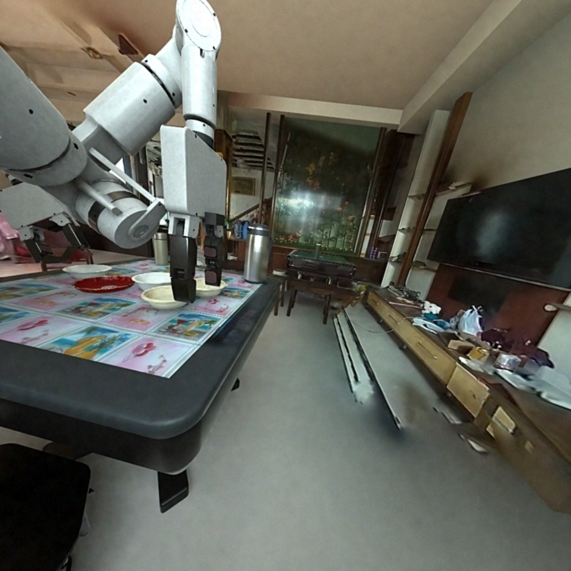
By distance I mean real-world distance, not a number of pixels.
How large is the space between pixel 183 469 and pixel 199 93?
2.140 feet

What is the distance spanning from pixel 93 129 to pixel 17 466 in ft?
2.965

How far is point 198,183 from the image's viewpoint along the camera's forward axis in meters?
0.317

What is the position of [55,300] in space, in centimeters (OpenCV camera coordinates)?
(-69.3, 4.5, 54.2)

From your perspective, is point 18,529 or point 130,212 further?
point 18,529

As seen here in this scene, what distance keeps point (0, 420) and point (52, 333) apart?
157 mm

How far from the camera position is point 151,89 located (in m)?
0.297

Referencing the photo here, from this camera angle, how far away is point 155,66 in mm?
295

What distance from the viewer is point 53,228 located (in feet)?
1.994

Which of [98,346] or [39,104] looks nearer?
[39,104]

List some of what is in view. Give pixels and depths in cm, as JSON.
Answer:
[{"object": "small red plate", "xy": [98, 287], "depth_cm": 65.8}, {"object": "large steel vacuum flask", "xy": [257, 262], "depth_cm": 92.1}, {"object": "small beige thermos bottle", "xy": [163, 260], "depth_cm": 105.1}]

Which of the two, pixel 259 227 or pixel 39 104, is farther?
pixel 259 227

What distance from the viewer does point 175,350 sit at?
40.7 cm

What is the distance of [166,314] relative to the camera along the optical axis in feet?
1.806

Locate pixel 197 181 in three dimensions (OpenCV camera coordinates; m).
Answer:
(-0.153, -0.180, 0.311)

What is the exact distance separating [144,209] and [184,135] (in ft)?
0.438

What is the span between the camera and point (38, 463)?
51.6 cm

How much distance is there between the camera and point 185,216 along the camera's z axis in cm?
31.0
